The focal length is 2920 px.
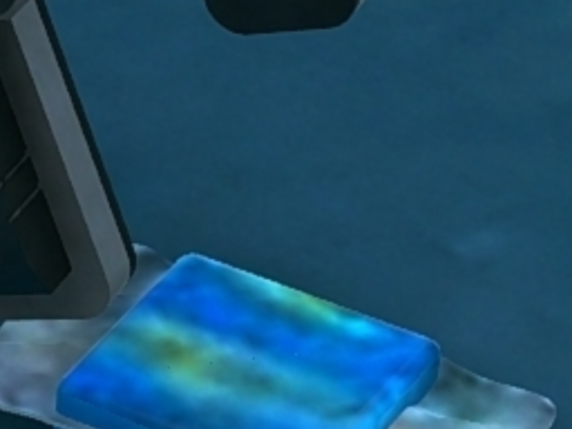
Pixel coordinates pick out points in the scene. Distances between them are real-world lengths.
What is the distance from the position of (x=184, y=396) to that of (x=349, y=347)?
0.024 m

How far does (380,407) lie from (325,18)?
0.168 feet

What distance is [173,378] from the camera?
1.186 feet

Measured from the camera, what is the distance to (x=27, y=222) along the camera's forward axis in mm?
313

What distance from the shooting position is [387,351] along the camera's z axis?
0.370 metres

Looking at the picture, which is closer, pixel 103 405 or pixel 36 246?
pixel 36 246

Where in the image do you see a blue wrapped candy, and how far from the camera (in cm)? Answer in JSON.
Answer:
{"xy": [195, 414], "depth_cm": 35.6}

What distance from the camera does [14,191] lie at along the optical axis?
1.021ft

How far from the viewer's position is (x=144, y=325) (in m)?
0.369

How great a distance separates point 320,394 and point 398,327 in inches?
0.71

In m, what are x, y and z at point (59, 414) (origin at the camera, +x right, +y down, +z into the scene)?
(-0.028, 0.025, 0.361)

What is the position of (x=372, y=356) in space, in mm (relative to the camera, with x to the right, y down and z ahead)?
(11, 18, 369)

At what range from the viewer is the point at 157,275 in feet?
1.267

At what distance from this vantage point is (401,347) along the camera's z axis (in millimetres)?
371

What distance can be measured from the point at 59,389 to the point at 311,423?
3.1 centimetres

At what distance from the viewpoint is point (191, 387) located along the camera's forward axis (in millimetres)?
360

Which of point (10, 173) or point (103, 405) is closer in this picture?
point (10, 173)
